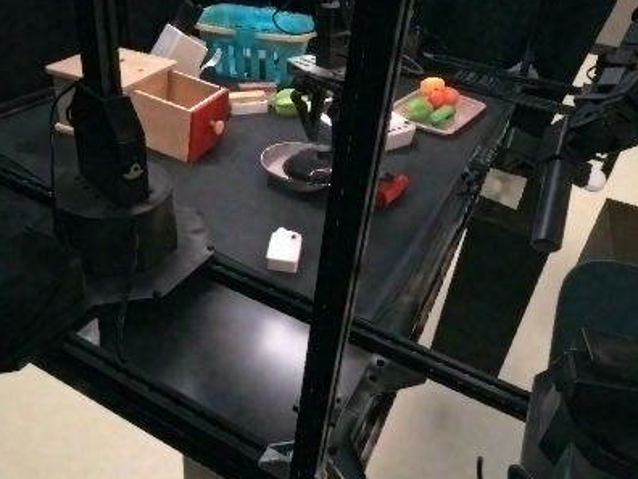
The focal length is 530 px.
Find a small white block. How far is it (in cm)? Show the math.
Location: (287, 242)
Opposite edges: (269, 247), (299, 252)
Apparent size = √((299 − 269)² + (252 − 247)²) = 30 px
Physical size ≈ 3.7 cm
Depth = focal length × physical size ÷ apparent size = 530 × 3.7 ÷ 30 = 65.4 cm
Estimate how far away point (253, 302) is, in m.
0.588
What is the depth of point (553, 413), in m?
0.420
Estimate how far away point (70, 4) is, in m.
0.980
